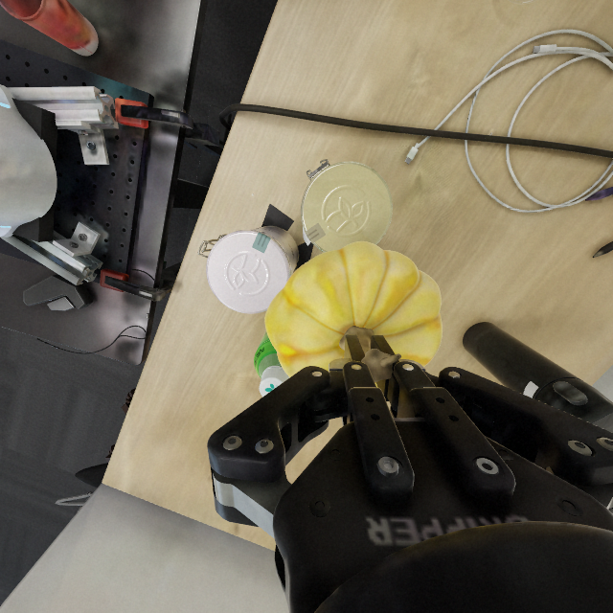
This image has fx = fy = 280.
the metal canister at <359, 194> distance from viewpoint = 28 centimeters.
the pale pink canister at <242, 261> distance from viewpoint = 30 centimeters.
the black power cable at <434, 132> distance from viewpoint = 39 centimeters.
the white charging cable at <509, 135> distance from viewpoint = 40 centimeters.
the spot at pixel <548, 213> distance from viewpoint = 43 centimeters.
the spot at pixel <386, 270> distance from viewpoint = 18 centimeters.
